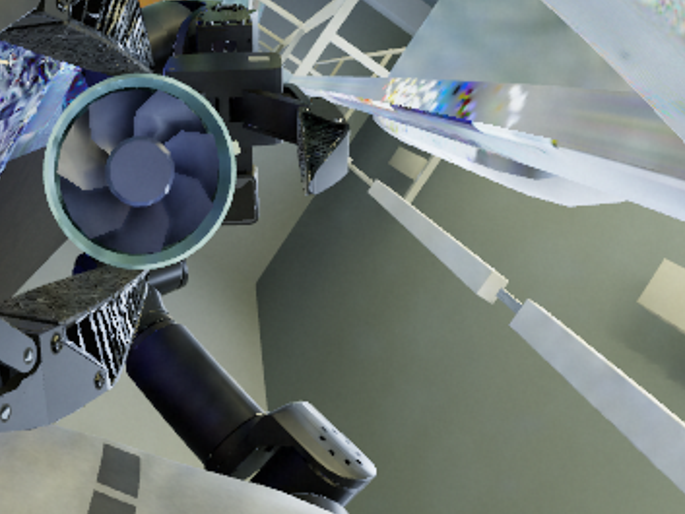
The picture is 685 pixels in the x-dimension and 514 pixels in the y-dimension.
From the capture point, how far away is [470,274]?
1.42 metres

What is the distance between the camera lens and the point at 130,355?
0.57 metres

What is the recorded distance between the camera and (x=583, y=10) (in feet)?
0.43

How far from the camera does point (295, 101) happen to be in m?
0.33

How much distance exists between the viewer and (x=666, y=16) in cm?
11.0

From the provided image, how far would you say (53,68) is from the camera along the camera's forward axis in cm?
54.2

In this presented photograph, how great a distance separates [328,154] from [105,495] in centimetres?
21.3

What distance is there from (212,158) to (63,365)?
94 mm

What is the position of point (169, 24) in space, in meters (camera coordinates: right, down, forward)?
(-0.156, -0.206, 0.466)

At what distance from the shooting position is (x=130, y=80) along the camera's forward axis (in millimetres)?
177

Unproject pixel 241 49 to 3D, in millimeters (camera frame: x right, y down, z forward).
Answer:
(-75, -152, 397)

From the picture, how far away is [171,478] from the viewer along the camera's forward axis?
0.32m

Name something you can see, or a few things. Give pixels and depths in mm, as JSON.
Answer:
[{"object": "blue-grey fan rotor", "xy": [129, 152], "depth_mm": 178}]
